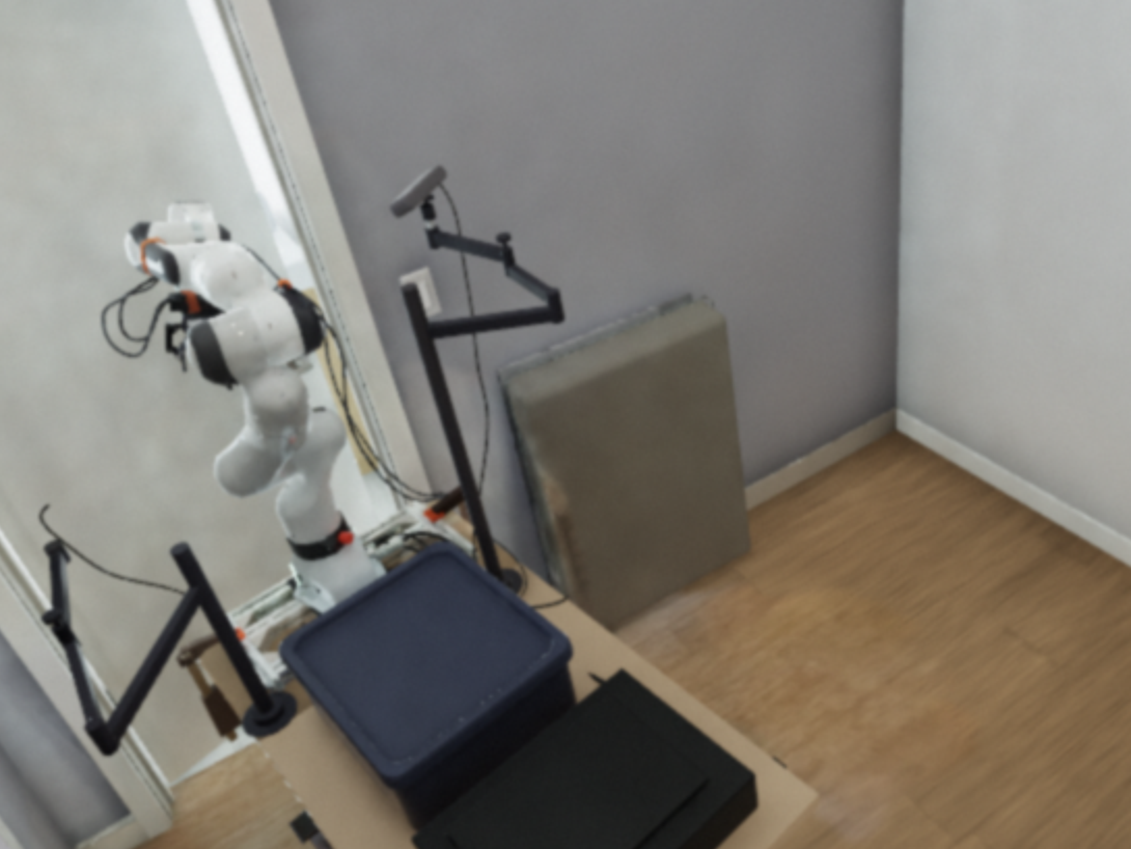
Could a parallel gripper set to 30 centimeters close around the grey rectangular slab? no
Can you measure the grey board located at (x=590, y=337) to the grey rectangular slab located at (x=604, y=493)? Round it. Tell me briefly. About 43 centimeters apart.
